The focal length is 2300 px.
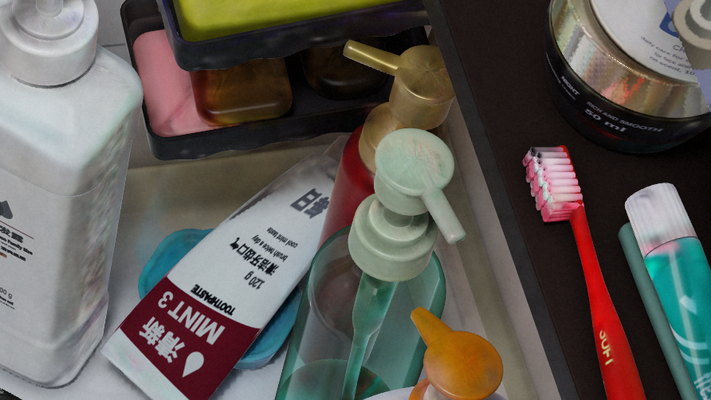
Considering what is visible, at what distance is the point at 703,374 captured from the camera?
74.9cm

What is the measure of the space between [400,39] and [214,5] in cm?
12.9

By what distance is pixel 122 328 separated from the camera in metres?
1.105

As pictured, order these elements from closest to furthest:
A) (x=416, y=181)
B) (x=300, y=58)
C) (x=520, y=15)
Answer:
(x=520, y=15) < (x=416, y=181) < (x=300, y=58)

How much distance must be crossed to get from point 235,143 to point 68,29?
0.128 meters

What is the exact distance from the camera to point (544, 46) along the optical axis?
0.802 meters

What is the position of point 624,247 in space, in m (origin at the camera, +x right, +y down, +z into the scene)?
(0.092, 0.016, 0.784)

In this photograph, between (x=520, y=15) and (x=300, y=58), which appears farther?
(x=300, y=58)

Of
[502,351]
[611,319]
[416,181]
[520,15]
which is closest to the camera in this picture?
[611,319]

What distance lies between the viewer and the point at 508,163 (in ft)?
2.625

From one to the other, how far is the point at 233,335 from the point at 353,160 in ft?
0.494

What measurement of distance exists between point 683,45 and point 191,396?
0.506 m

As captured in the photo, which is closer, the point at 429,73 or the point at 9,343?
the point at 429,73

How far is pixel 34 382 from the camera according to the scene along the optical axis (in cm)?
111.3

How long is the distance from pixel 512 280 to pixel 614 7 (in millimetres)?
387

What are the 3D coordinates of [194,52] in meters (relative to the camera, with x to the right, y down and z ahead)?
(-0.067, -0.061, 0.956)

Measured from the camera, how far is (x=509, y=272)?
3.723ft

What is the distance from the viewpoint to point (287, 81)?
1019 mm

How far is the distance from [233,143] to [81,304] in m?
0.110

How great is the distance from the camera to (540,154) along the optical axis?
789 mm

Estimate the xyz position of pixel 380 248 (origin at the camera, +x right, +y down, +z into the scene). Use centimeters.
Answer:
(1.0, 2.0, 94.5)

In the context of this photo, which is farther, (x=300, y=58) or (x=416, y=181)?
(x=300, y=58)

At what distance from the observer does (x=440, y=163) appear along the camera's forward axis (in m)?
0.917
